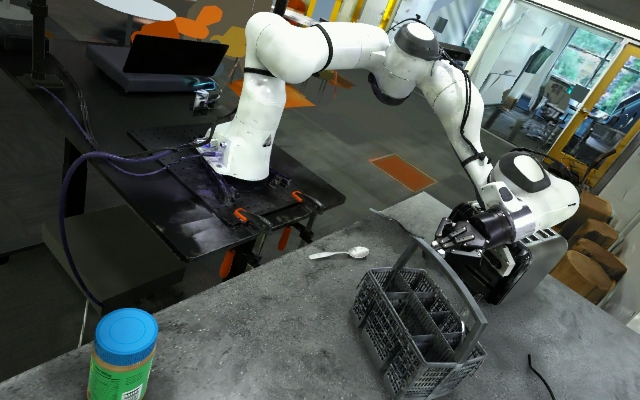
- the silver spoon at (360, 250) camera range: 104.3 centimeters
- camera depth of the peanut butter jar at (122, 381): 49.6 centimeters
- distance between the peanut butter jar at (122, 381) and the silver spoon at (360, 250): 65.6 centimeters
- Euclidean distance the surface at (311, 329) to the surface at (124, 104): 94.3 centimeters
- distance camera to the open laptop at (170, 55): 134.4 centimeters
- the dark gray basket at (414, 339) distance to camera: 70.4 centimeters
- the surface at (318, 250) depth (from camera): 99.6 centimeters
